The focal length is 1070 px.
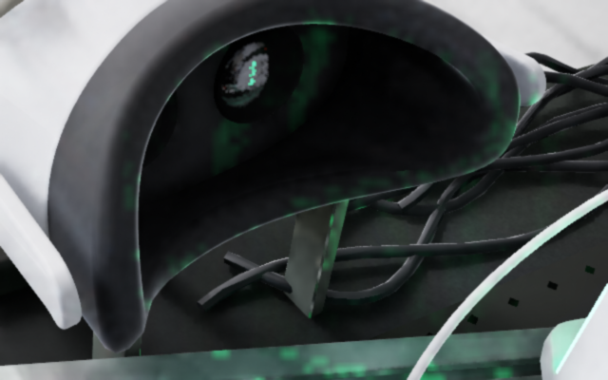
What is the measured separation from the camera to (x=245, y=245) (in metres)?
0.533

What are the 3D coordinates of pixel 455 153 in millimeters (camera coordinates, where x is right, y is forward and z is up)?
(59, 420, 14)

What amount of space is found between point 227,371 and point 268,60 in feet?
0.400

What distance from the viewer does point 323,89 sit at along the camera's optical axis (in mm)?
464

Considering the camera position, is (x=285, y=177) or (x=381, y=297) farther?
(x=381, y=297)

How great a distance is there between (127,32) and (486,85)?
0.439ft

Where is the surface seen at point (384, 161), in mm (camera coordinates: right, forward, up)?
(33, 437, 12)

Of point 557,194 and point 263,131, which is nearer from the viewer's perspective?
point 263,131

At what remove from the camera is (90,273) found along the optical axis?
0.309 meters

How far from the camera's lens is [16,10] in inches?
14.77

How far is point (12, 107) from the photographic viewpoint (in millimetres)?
346

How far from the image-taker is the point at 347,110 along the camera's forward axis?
0.462m

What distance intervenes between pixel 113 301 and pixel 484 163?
0.567 feet

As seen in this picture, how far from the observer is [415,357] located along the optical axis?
1.402 ft

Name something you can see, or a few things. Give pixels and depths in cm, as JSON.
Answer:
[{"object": "grey upright support", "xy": [309, 286], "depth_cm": 49.3}]

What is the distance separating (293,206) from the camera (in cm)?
43.3

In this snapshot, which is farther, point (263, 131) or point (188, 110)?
point (263, 131)

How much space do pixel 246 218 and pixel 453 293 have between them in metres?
0.148
